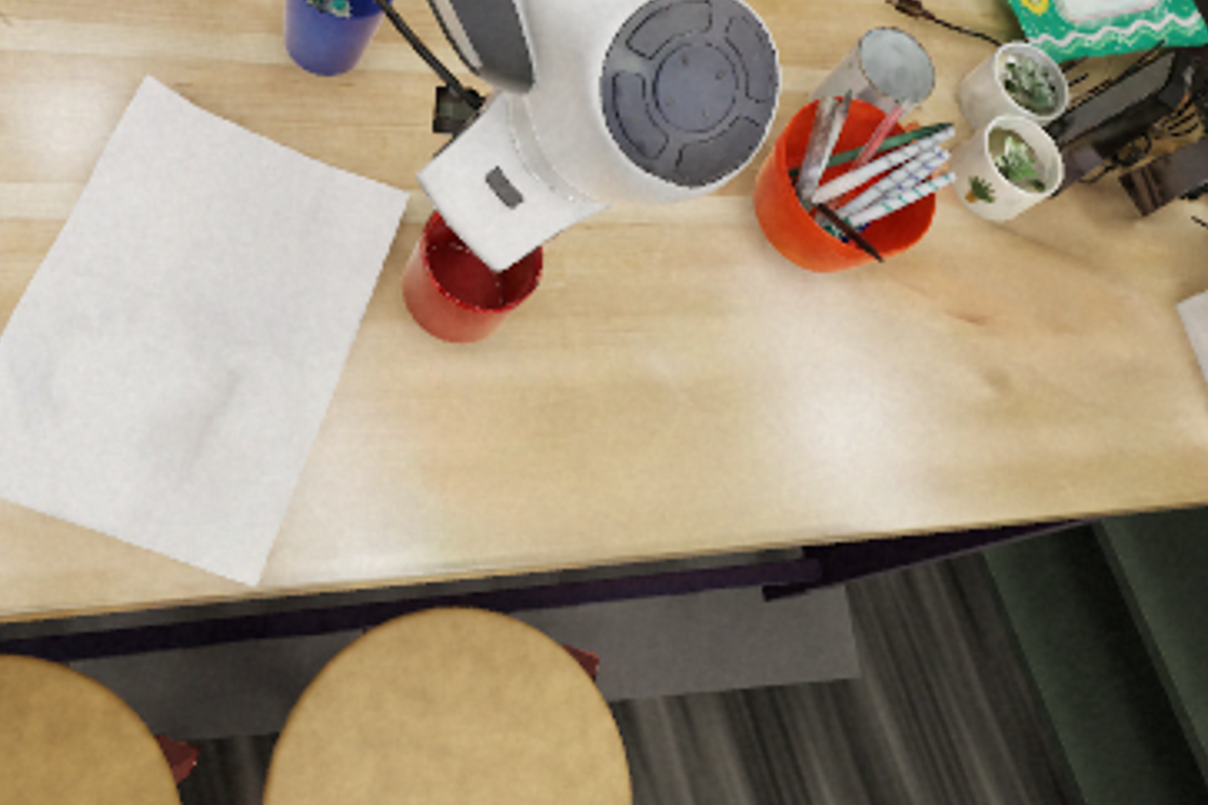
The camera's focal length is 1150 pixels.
(1) Find which of the grey cup located at (900, 58) and the white paper located at (214, 241) lies farther from the camera. Answer in a sentence.
Solution: Looking at the grey cup located at (900, 58) and the white paper located at (214, 241), the one further back is the grey cup.
(2) Let's figure out how wide the white paper located at (214, 241) is. I need it in cm. Answer in a sentence.
Solution: Edge to edge, the white paper located at (214, 241) spans 20.7 cm.
(3) the red container located at (790, 217) or the white plant pot located at (1003, 71) nearer to camera
Answer in a sentence.
Solution: Checking the red container located at (790, 217) against the white plant pot located at (1003, 71), the one with less depth is the red container.
